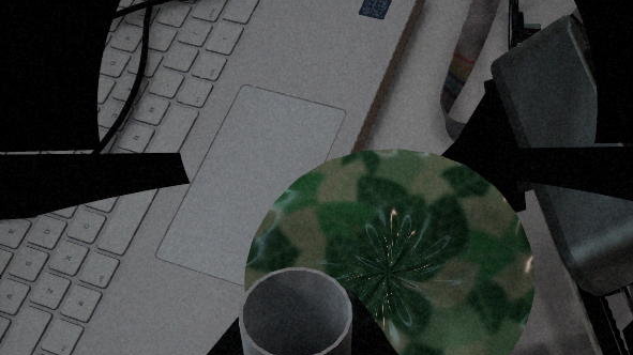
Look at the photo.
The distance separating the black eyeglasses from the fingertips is 311 mm.
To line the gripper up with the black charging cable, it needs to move 118 mm left.
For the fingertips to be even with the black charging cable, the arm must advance 289 mm.
